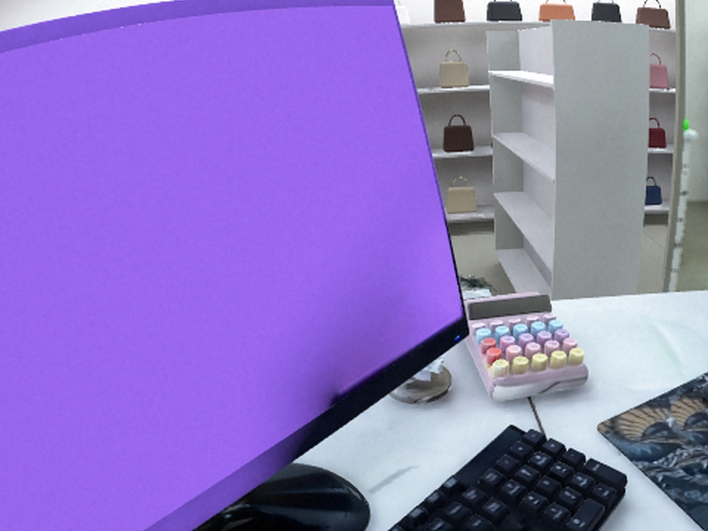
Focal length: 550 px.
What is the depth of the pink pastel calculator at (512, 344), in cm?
59.4
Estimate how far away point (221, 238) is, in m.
0.288
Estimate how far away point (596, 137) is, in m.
1.915
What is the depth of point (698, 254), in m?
1.465
